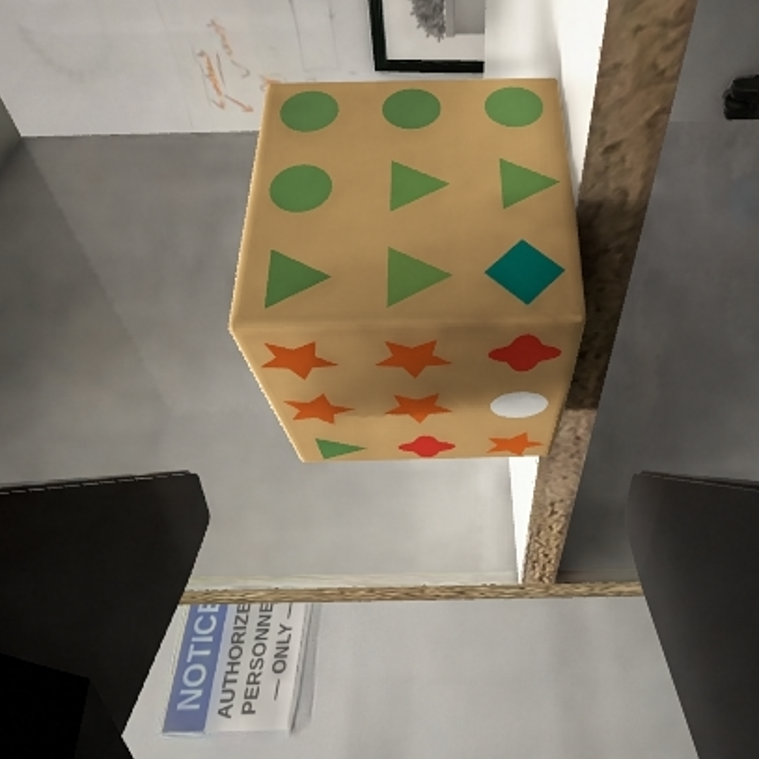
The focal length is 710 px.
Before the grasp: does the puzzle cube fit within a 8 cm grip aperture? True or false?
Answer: true
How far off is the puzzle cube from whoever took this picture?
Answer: 11.9 cm
